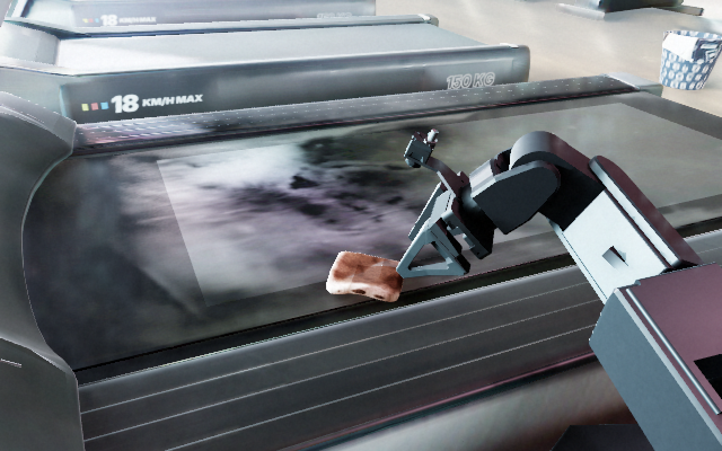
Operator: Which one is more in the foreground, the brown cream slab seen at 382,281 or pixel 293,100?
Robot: The brown cream slab seen at 382,281
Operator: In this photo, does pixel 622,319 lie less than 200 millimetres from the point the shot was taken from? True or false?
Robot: False
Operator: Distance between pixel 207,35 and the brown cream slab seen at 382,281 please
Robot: 1836 millimetres
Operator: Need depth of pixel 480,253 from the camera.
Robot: 591 millimetres
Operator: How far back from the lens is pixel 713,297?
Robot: 447 millimetres
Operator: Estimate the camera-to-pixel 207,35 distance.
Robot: 2238 millimetres
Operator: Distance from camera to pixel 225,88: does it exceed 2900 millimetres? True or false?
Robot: False
